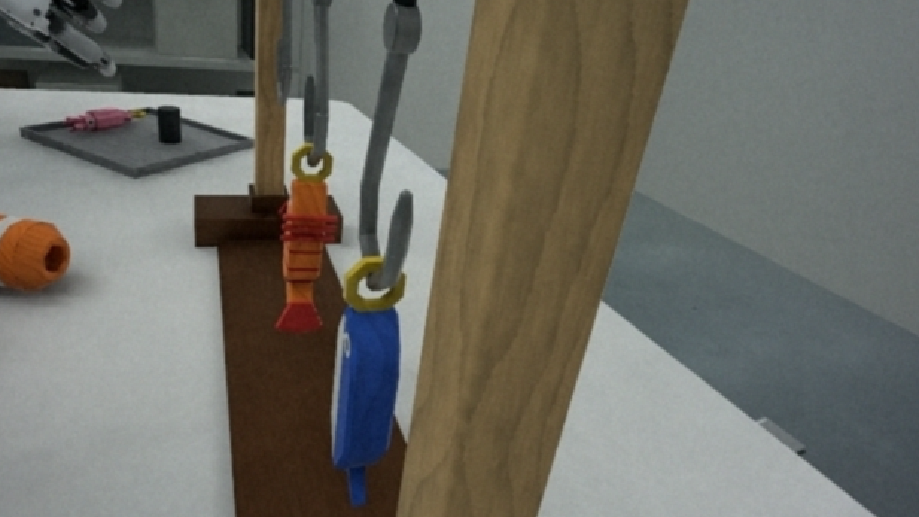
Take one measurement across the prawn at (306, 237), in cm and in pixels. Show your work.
True span ≈ 1.9 cm
Opposite edges: (280, 237), (334, 239)
Span in the image = √((334 − 280)² + (239 − 237)²) = 54 px
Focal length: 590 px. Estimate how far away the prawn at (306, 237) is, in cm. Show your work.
Depth = focal length × true span ÷ span in the image = 590 × 1.9 ÷ 54 = 20.8 cm
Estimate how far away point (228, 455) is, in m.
0.20
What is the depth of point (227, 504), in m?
0.19
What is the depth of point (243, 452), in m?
0.20
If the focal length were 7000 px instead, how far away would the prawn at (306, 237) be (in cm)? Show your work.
Depth = focal length × true span ÷ span in the image = 7000 × 1.9 ÷ 54 = 246.3 cm
